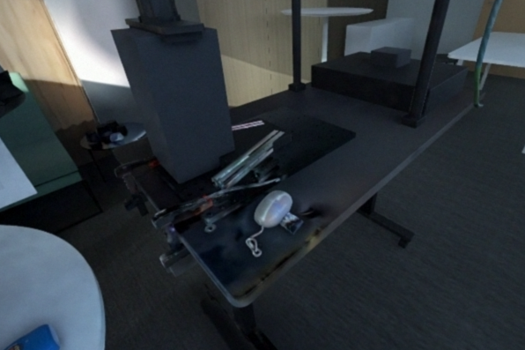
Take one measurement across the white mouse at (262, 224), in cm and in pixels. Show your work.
Real size ~ 12.1 cm
Opposite edges: (248, 246), (284, 191)
Size in the image = sqrt((284 - 248)**2 + (246 - 191)**2) = 66 px
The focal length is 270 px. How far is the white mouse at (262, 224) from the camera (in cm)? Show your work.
Depth = focal length * real size / size in the image = 270 * 12.1 / 66 = 49.5 cm
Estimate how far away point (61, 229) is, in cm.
164.0
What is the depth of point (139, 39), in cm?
40.9
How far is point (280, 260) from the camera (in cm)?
40.8
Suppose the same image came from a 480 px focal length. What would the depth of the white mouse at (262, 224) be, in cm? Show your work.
Depth = focal length * real size / size in the image = 480 * 12.1 / 66 = 88.0 cm
